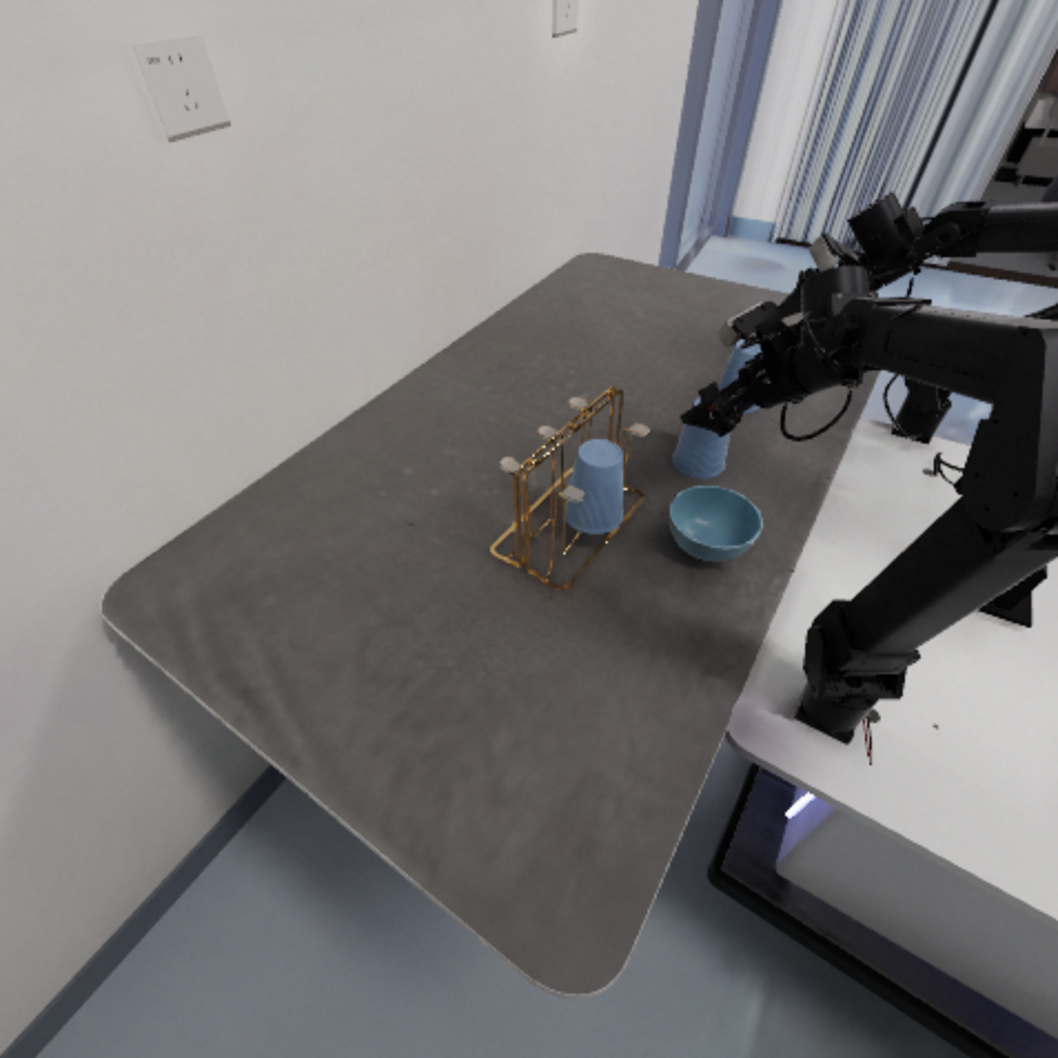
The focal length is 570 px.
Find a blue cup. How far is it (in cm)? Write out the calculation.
Pixel: (602, 462)
Endpoints: (594, 439), (594, 533)
Span in pixels = 533 - 439 = 94 px
Actual span ≈ 12.7 cm
Distance from the camera = focal length * actual span / span in pixels = 570 * 12.7 / 94 = 77.0 cm
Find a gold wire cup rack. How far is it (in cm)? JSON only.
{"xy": [548, 435], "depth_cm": 77.0}
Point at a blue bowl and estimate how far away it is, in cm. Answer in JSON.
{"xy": [715, 524], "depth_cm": 82.6}
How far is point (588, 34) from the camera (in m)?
1.241
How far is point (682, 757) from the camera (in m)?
0.609
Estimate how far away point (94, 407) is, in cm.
70.7
